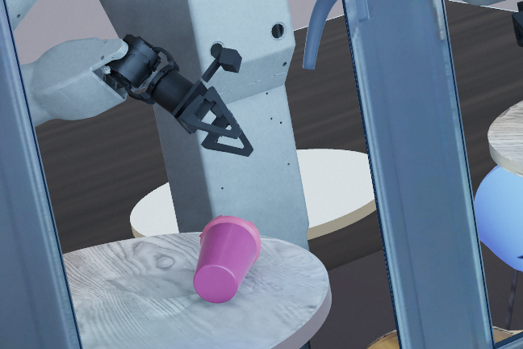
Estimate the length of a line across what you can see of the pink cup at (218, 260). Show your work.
Physical size ~ 7.4 cm
Edges: (199, 251), (246, 274)
Size in the image = sqrt((246 - 199)**2 + (274 - 251)**2) = 52 px
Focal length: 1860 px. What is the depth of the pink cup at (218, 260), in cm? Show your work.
Depth = focal length * physical size / size in the image = 1860 * 7.4 / 52 = 264.7 cm
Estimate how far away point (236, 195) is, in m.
3.181
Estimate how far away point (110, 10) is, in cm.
325.6
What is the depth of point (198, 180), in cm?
317.2
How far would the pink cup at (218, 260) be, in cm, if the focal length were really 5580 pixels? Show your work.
Depth = focal length * physical size / size in the image = 5580 * 7.4 / 52 = 794.1 cm
